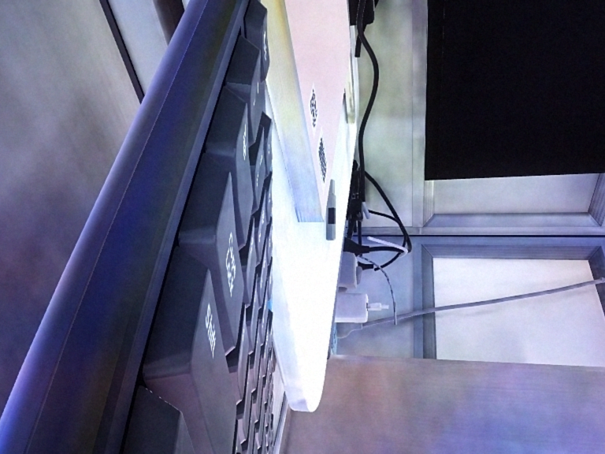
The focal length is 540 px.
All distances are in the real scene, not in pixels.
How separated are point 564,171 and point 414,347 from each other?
0.30 metres

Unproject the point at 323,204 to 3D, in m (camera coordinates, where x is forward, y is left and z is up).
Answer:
(0.336, -0.013, 0.014)

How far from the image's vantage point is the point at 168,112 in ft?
0.26

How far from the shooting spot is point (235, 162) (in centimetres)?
8.8

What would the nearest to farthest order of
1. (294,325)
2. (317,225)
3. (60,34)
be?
1. (60,34)
2. (294,325)
3. (317,225)

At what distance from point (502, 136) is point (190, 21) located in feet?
1.92

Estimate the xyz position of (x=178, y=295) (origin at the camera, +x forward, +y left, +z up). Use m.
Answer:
(0.064, 0.015, -0.008)

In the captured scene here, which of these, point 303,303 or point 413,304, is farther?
point 413,304

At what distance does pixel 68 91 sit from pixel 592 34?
1.716ft

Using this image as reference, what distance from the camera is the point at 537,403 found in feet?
1.81

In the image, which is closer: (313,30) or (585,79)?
(313,30)

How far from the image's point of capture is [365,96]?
737mm

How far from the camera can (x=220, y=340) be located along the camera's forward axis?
8.0 centimetres

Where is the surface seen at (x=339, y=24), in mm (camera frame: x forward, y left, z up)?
(406, -28, 153)

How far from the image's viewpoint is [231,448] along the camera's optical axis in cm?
9.0

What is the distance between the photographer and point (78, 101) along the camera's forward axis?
212 mm

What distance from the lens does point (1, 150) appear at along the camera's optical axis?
6.76 inches

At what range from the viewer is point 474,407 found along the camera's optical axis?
556 mm

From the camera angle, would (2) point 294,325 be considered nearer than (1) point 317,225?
Yes

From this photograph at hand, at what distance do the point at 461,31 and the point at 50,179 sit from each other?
1.549ft

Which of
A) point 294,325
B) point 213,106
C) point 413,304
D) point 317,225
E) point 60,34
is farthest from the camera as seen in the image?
point 413,304

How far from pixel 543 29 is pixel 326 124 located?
12.75 inches

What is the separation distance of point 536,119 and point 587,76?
2.56 inches
